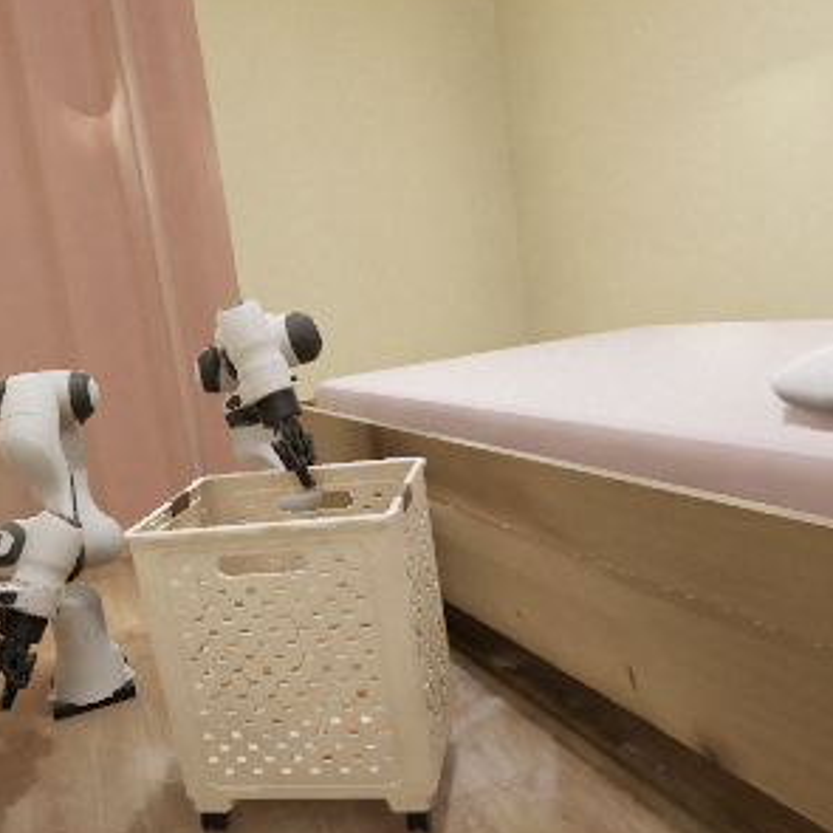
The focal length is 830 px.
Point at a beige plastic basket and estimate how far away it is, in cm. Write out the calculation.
Location: (213, 712)
Edges: (271, 471), (313, 798)
Size in pixels = sqrt((313 - 271)^2 + (798 - 471)^2) = 330 px
True size ≈ 52.7 cm
Distance = focal length * true size / size in pixels = 830 * 52.7 / 330 = 132.5 cm
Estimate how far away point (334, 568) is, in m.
1.152
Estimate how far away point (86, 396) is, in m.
1.758
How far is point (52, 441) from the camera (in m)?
1.627
